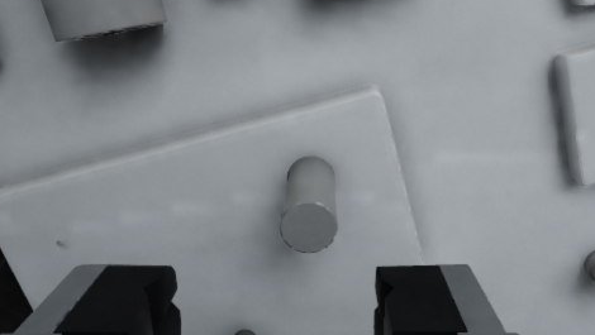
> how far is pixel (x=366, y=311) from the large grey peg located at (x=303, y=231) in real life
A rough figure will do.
Approx. 7 cm.
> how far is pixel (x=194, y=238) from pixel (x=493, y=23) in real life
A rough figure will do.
Approx. 13 cm.
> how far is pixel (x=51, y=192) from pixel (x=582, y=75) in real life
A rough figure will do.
Approx. 19 cm.
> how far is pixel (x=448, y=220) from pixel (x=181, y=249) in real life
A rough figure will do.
Approx. 10 cm.
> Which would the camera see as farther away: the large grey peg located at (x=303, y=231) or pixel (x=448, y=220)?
Pixel (x=448, y=220).
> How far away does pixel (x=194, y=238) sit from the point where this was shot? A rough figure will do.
Approx. 17 cm.
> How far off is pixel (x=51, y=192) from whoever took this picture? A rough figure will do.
Approx. 16 cm.
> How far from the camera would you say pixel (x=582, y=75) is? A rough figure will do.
Approx. 14 cm.
